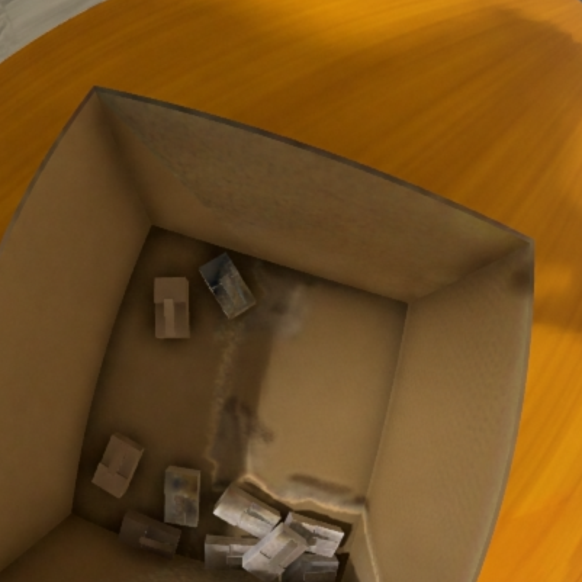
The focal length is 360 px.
the point at x=295, y=177 or the point at x=169, y=304 in front:
the point at x=295, y=177
range to the point at x=71, y=494:
10.8cm
3D dist the point at x=463, y=472 to the point at x=295, y=177:
8.2cm
the point at x=431, y=492 camera range:
8.3cm
